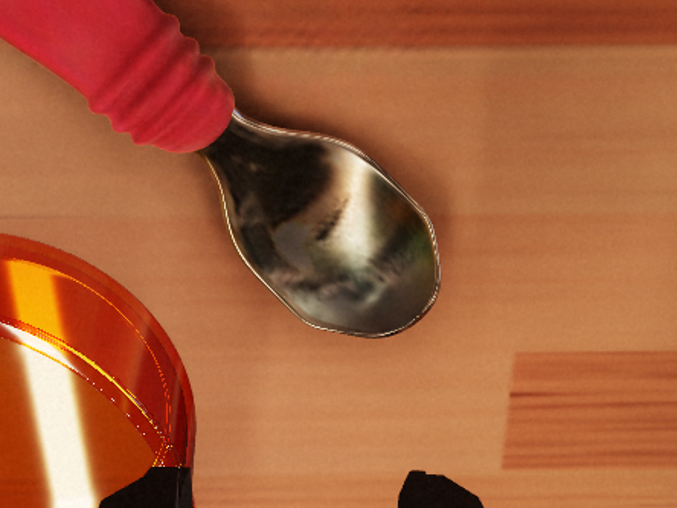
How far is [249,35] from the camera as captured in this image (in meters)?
0.162

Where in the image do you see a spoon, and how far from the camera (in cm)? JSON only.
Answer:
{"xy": [107, 34], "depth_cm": 14.5}

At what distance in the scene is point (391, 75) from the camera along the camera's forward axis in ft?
0.543

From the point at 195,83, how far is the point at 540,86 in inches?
2.39

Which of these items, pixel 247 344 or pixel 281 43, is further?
pixel 247 344

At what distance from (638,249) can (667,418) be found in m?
0.040

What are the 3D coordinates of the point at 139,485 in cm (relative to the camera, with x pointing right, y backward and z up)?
(-2.7, -12.6, -3.1)

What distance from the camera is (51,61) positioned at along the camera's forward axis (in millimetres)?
147

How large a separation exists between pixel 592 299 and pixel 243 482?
8.2 cm

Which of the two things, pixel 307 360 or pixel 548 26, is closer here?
pixel 548 26

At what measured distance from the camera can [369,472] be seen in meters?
0.200

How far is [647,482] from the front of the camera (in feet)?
0.672

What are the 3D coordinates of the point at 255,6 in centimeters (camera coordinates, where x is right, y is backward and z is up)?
(-1.4, -16.0, 4.1)

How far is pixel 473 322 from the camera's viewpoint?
18.6cm

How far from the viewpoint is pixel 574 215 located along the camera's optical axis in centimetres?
17.8

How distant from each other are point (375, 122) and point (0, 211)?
2.76 inches

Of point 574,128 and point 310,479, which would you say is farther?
point 310,479

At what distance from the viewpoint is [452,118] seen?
16.9 cm
